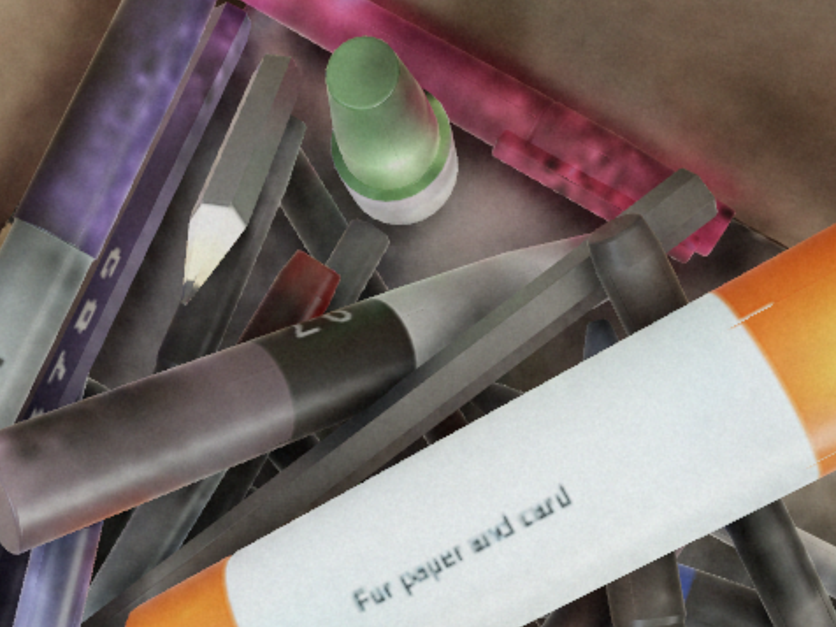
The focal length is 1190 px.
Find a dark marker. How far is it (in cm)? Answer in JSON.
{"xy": [276, 385], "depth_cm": 14.4}
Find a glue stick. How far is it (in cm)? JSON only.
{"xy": [777, 334], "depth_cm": 12.2}
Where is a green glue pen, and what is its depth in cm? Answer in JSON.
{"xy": [390, 125], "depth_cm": 15.1}
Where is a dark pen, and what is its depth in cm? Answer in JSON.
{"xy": [652, 587], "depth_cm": 14.5}
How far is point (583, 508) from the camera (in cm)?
12.7
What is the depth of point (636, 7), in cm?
13.9
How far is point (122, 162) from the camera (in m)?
0.154
